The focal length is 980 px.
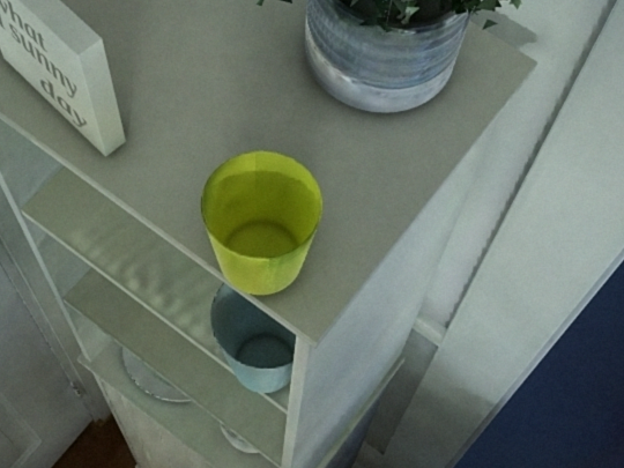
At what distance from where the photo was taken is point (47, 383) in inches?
74.32

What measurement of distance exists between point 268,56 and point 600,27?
0.857ft

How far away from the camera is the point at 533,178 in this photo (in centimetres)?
93.5

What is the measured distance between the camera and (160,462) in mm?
1888

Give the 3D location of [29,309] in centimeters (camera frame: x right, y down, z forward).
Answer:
(-46.2, 12.3, 160.8)

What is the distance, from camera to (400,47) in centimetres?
67.6

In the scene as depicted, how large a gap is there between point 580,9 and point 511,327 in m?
0.542

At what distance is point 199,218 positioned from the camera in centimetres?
71.0

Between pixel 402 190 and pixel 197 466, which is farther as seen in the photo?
pixel 197 466

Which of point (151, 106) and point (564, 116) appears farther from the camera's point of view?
point (564, 116)

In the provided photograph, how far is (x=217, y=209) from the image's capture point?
2.167ft

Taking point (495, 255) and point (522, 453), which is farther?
point (522, 453)

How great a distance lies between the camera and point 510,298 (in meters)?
1.155

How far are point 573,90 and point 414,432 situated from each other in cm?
110.7

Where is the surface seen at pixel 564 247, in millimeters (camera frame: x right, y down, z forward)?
(258, 14, 995)

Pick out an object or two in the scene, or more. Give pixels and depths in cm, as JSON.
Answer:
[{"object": "plant", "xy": [407, 26], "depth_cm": 65.7}, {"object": "yellow green container", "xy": [268, 197], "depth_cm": 68.0}, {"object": "small sign", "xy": [67, 81], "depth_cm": 66.7}]

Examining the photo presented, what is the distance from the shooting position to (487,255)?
111.2cm

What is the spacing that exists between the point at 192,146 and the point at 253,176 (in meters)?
0.096
